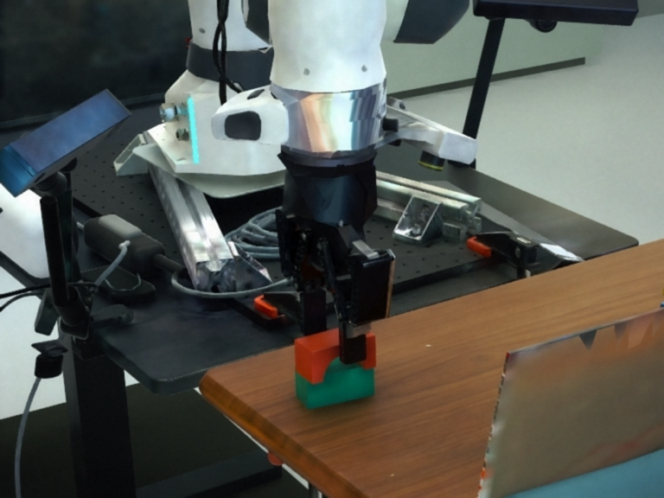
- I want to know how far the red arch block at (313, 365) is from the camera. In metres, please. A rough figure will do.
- 1.2 meters or so.
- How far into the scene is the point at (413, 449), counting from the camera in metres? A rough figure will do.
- Close to 1.2 meters.
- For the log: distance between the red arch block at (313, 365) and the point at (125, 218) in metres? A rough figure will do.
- Best guess: 0.6 meters.
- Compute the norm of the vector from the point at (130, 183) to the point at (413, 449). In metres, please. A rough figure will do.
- About 0.8 meters, straight-line.
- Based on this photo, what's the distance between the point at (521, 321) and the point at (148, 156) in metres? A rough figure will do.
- About 0.6 meters.
